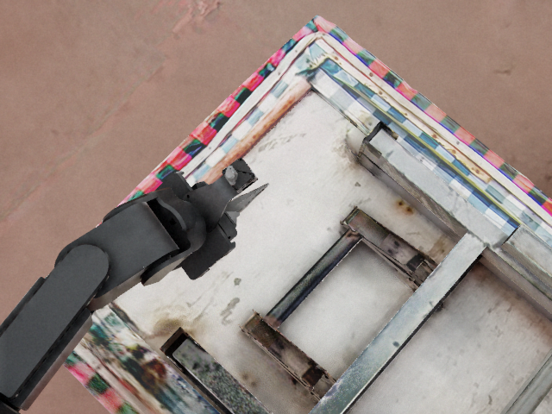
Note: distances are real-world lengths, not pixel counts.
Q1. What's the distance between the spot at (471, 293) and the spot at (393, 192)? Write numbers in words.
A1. sixteen centimetres

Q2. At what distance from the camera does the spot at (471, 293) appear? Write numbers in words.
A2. ninety-seven centimetres

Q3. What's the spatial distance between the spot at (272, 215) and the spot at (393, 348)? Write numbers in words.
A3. twenty-three centimetres

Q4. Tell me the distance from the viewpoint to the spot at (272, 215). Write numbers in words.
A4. ninety-nine centimetres

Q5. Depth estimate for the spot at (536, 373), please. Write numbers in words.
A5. eighty-five centimetres

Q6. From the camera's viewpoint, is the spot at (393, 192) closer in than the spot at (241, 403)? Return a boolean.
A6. false

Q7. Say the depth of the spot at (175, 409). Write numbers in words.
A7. ninety-two centimetres

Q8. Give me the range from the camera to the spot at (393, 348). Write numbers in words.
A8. eighty-nine centimetres

